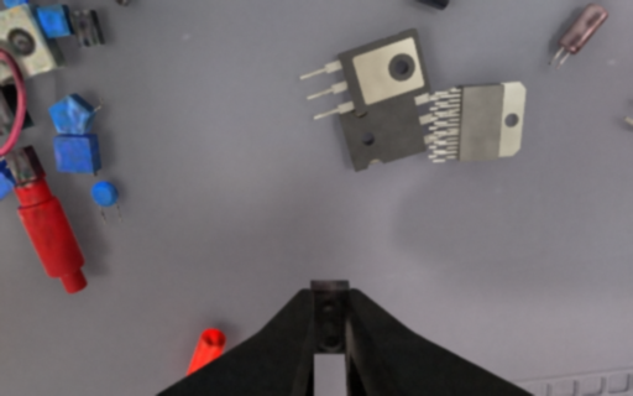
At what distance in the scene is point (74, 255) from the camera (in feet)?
0.42

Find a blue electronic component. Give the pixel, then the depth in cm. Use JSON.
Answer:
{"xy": [79, 160], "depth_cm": 12.1}

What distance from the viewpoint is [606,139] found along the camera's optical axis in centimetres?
12.5

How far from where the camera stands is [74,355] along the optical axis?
15.1cm

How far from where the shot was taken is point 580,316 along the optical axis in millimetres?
146

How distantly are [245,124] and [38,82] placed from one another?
2.19 inches

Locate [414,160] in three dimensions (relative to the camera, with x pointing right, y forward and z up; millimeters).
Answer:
(28, 127, 11)

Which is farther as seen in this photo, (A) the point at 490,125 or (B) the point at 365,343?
(A) the point at 490,125

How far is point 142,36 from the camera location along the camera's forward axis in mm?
116

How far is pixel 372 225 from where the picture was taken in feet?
0.44

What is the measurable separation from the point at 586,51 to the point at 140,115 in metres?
0.12

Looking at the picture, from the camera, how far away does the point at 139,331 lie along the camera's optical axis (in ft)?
0.48

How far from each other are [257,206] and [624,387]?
0.14m

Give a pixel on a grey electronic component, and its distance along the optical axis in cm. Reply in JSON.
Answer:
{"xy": [498, 98], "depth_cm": 11.5}

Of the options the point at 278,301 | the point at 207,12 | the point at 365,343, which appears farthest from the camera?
the point at 278,301

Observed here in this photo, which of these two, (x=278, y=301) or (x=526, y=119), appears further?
(x=278, y=301)

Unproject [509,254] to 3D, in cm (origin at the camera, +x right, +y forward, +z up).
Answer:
(6.0, 13.8, -1.7)

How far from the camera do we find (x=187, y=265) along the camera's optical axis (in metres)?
0.14

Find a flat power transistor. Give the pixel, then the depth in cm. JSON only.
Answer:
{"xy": [367, 90], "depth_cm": 11.5}
